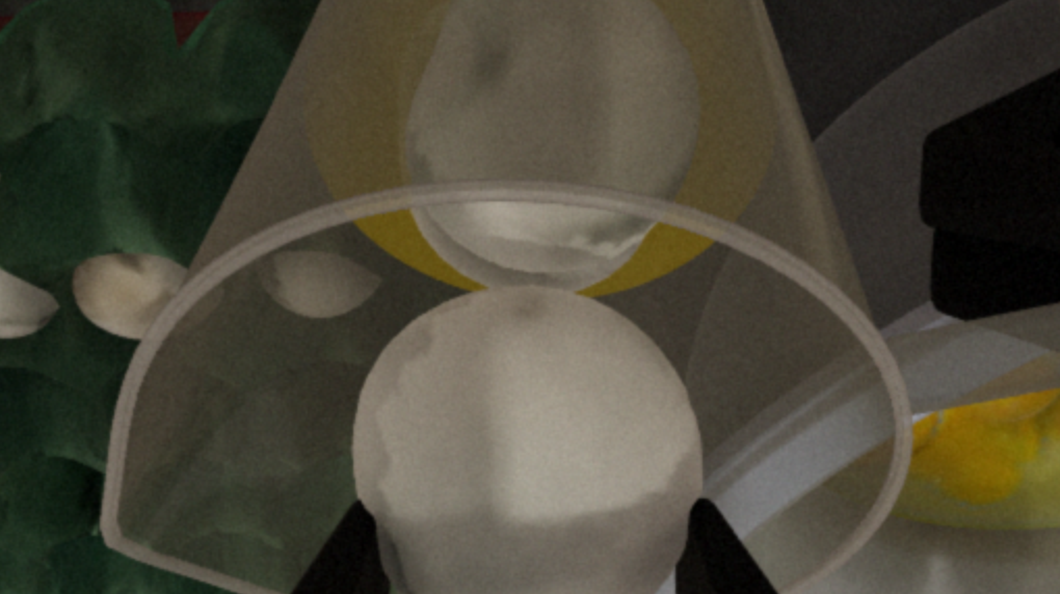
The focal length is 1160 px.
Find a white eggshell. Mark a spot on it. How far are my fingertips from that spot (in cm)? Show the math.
Where the fingertips would meet: at (533, 531), depth ≈ 14.1 cm
White eggshell: at (545, 480), depth ≈ 12.1 cm
Ahead = object depth - fingertip depth = 12.1 - 14.1 = -2.0 cm
Right of the fingertips ≈ 0.1 cm
Down from the fingertips ≈ -0.7 cm
Distance = √(ahead² + right² + down²) = √((-2.0)² + 0.1² + (-0.7)²) = 2.1 cm
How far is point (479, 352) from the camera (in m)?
0.126
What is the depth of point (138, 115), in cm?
29.6
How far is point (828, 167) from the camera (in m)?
0.321
